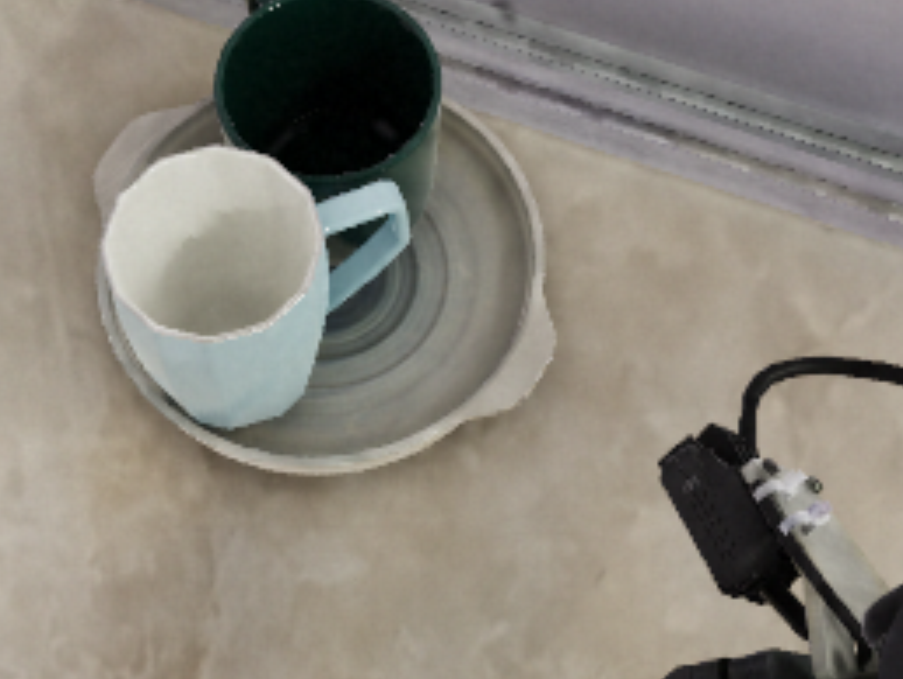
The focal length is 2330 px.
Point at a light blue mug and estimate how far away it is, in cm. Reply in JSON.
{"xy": [246, 271], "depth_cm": 96.1}
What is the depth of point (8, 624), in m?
0.937
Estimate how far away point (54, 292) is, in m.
1.000
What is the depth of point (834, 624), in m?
0.666
